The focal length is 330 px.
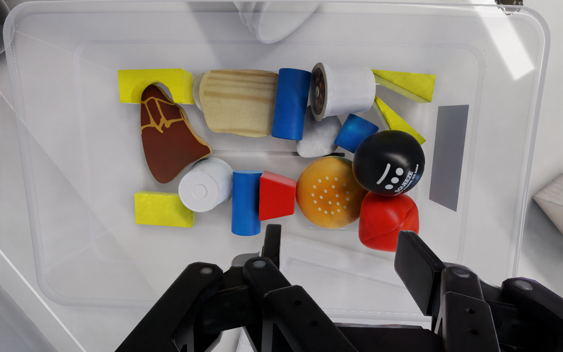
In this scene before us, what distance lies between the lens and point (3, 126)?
1.008 ft

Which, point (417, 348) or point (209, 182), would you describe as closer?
point (417, 348)

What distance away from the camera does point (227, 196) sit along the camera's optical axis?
0.321 m

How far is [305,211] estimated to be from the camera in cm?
31.6

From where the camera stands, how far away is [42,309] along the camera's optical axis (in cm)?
24.6

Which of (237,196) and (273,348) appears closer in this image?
(273,348)

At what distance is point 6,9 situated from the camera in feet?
0.966

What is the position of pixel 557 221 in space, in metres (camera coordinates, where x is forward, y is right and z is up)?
(0.316, 0.268, -0.044)

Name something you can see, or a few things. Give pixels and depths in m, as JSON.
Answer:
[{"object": "yellow toy wedge", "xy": [409, 86], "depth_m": 0.282}, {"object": "small white container", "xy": [199, 191], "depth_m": 0.288}, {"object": "toy steak", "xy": [164, 126], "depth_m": 0.312}, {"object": "toy red block", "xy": [281, 190], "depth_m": 0.289}, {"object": "white coffee pod", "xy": [333, 97], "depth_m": 0.266}]

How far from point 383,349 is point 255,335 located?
0.155ft

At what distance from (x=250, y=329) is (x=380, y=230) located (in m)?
0.182

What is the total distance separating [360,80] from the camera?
270 millimetres

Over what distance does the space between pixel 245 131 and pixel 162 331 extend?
24.0cm

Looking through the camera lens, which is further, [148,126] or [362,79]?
[148,126]

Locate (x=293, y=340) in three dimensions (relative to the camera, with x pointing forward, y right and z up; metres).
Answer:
(0.081, 0.003, -0.041)

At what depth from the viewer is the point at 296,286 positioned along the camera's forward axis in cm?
9.9

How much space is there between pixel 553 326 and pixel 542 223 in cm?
29.3

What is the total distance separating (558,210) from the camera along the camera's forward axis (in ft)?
0.973
